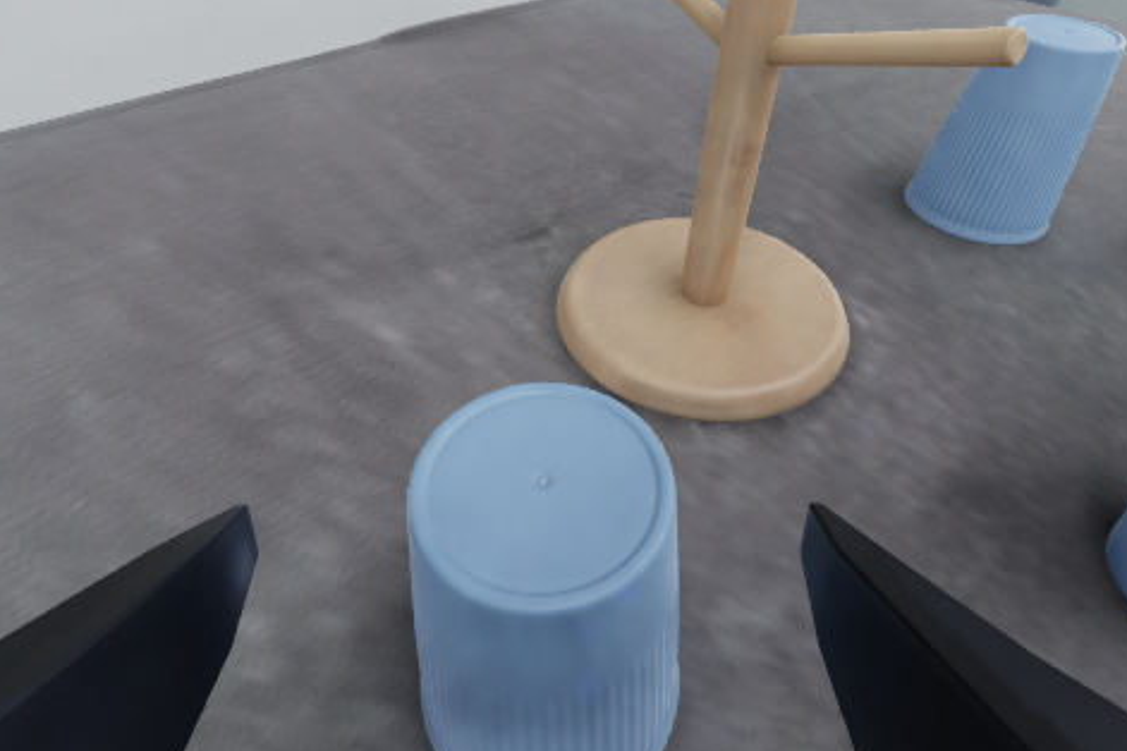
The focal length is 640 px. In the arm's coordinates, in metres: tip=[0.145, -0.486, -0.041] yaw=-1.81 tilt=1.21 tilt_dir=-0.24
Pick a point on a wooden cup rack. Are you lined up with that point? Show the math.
Wooden cup rack: pixel (652, 328)
Going straight down, the gripper lands at: (534, 586)
Offset right in the image ~ 0.047 m
Offset up in the image ~ 0.169 m
Image right, in the arm's axes = (cos(yaw), sin(yaw)) = (cos(-1.81), sin(-1.81)) = (-0.237, -0.972)
Image up, in the arm's axes = (-sin(yaw), cos(yaw)) = (0.972, -0.237)
Move = offset right * image right + offset up * image up = 0.047 * (-0.237, -0.972) + 0.169 * (0.972, -0.237) = (0.153, -0.086) m
New position = tip + move = (0.145, -0.486) + (0.153, -0.086) = (0.298, -0.572) m
Distance to move = sqrt(0.153**2 + (-0.086)**2) = 0.176 m
Lined up (within 0.02 m)? 0.176 >= 0.02, so no
